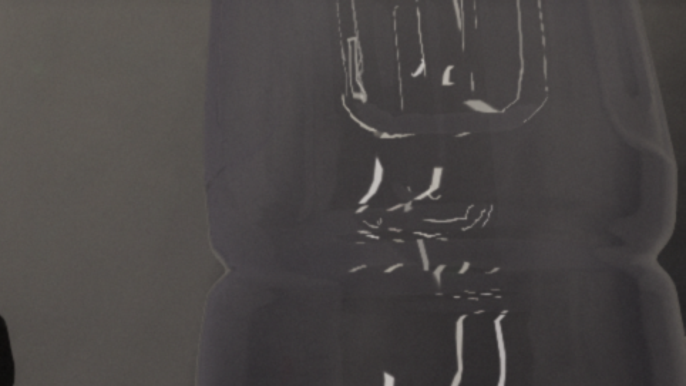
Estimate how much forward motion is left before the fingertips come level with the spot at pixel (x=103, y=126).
9.2 cm
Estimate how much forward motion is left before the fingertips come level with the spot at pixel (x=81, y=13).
11.5 cm
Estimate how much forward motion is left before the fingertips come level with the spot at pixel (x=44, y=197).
8.4 cm
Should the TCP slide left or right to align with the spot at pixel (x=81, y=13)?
left
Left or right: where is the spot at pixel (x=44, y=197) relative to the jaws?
left
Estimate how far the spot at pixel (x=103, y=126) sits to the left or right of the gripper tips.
left: 5.5 cm
